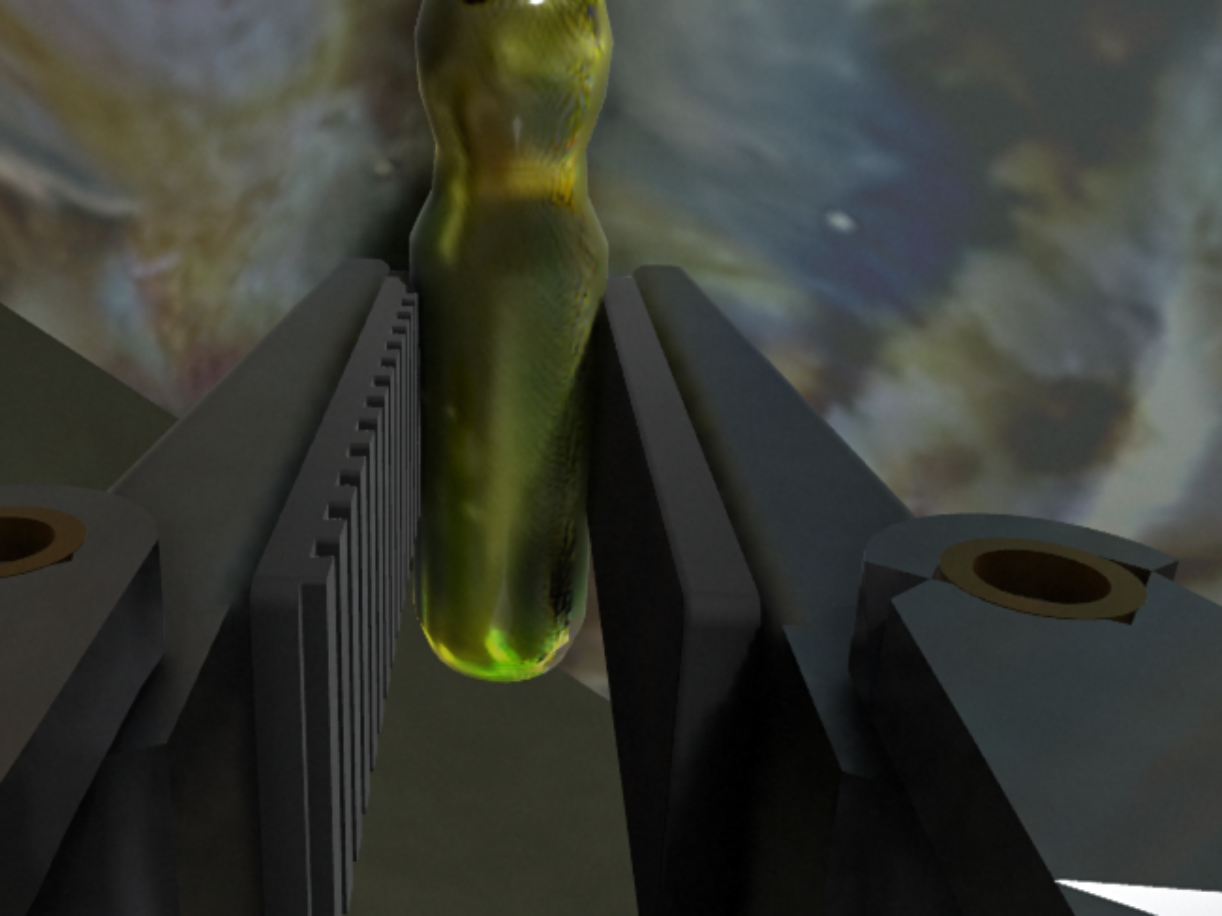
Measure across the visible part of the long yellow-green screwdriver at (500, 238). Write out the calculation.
Physical size ≈ 1.5 cm
Edges: (409, 236), (606, 241)
Apparent size = √((606 - 409)² + (241 - 236)²) = 197 px
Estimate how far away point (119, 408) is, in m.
1.070
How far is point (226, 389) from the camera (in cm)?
7.4
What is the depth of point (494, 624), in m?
0.116
